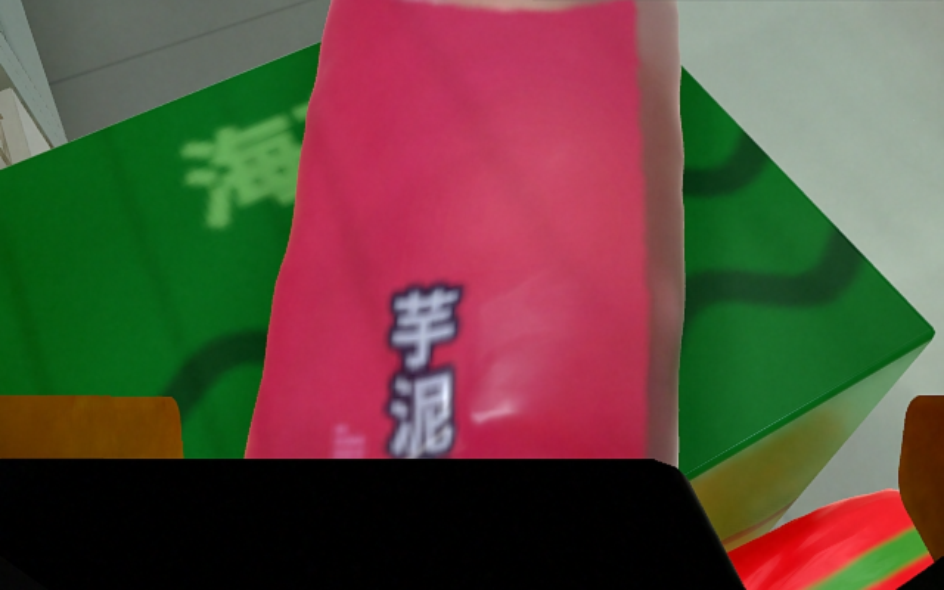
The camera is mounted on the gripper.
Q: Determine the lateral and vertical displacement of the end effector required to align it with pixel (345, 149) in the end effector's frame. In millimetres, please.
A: Left by 33 mm, up by 31 mm
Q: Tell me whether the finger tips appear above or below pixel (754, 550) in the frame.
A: Above
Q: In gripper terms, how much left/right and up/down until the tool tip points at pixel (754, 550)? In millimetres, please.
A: Right by 74 mm, down by 91 mm
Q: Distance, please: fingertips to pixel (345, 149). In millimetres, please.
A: 81 mm
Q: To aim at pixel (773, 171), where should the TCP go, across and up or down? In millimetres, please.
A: Right by 65 mm, up by 21 mm
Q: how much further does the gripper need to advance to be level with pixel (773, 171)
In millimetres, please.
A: 111 mm
